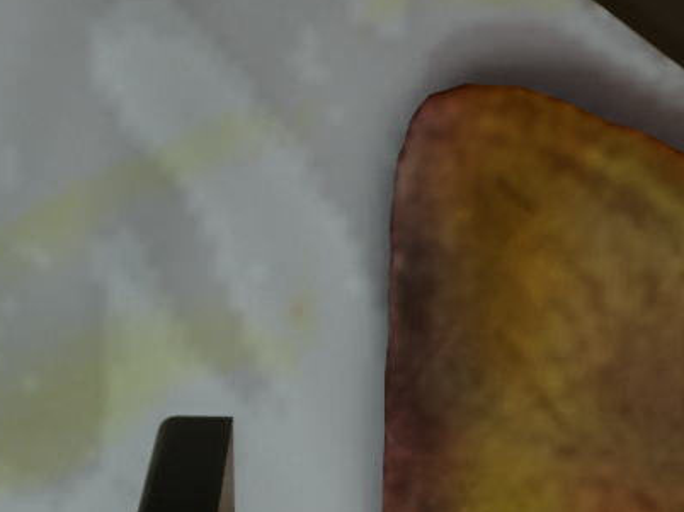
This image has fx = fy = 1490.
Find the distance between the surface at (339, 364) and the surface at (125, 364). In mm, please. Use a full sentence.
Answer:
Going straight from the surface at (339, 364) to the surface at (125, 364) covers 31 millimetres.
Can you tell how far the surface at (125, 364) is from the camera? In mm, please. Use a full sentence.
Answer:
The image puts the surface at (125, 364) at a depth of 212 millimetres.
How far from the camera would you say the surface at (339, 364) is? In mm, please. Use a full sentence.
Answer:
The surface at (339, 364) lies at roughly 213 millimetres from the camera.
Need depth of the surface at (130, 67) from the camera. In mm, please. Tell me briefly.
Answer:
The depth of the surface at (130, 67) is 200 millimetres.
